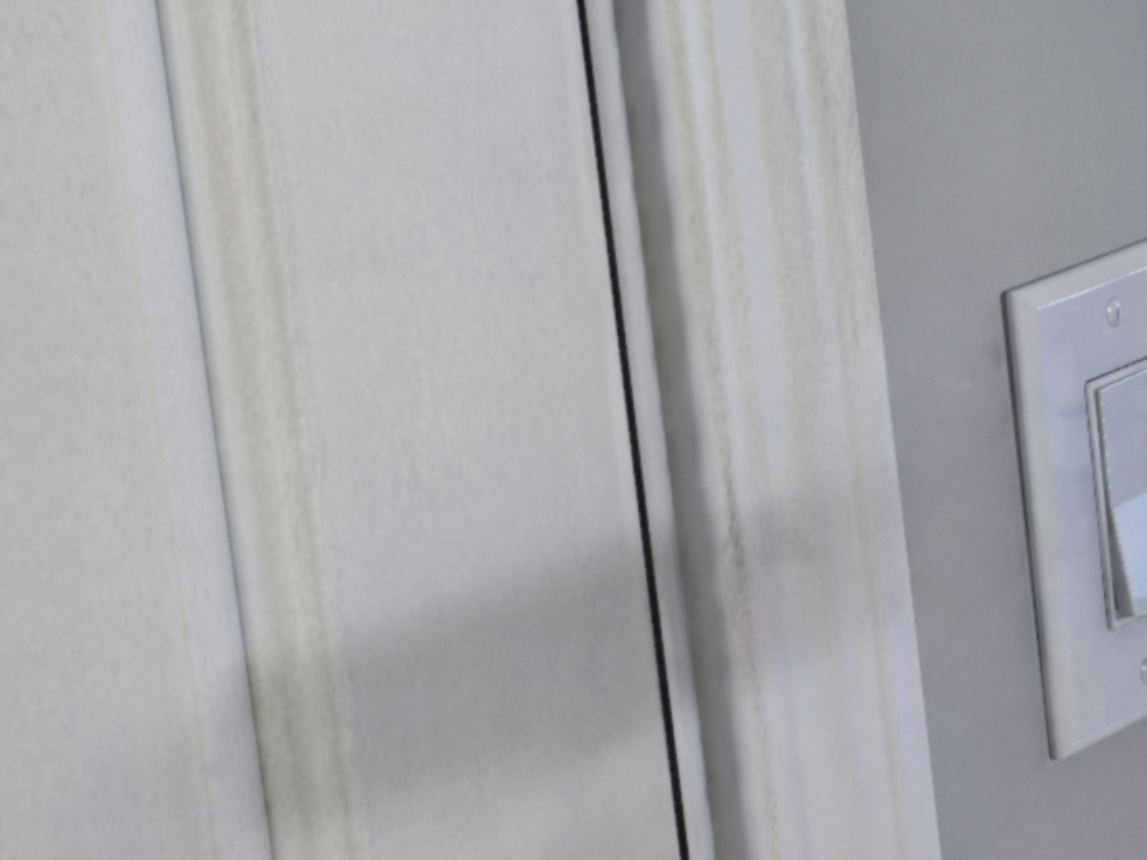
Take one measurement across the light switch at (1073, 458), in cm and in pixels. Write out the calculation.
Physical span ≈ 12.6 cm
Edges: (1073, 265), (1073, 752)
Span in pixels = 752 - 265 = 487 px
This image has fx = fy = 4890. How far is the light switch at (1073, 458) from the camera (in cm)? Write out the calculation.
Depth = focal length · physical span / span in pixels = 4890 · 12.6 / 487 = 126.5 cm
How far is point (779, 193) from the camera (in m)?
1.155
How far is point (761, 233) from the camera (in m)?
1.153
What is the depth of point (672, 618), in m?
1.159
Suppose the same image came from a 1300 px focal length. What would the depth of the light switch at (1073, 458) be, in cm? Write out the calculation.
Depth = focal length · physical span / span in pixels = 1300 · 12.6 / 487 = 33.6 cm
